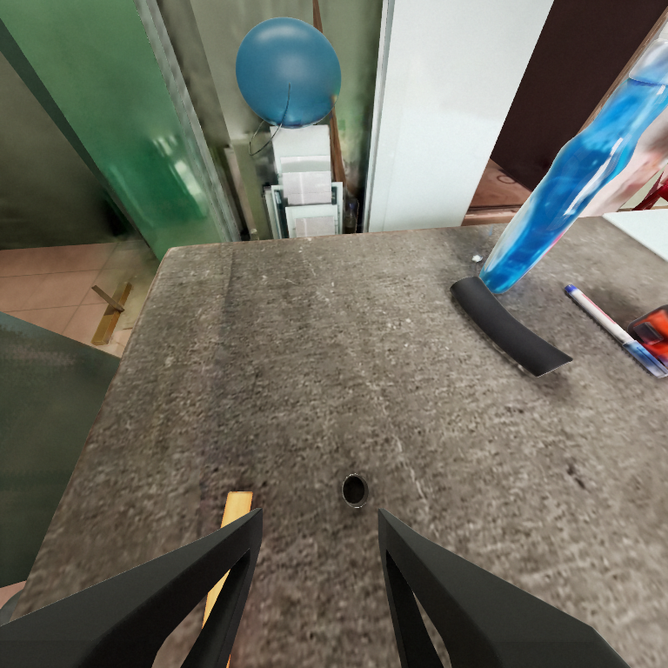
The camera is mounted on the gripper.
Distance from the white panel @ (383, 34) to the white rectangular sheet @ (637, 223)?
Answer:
approx 99 cm
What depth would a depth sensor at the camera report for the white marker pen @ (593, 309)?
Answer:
That's 28 cm.
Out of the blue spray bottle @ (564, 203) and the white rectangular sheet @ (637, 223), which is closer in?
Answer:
The blue spray bottle sits closer.
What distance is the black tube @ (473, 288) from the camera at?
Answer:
27 cm.
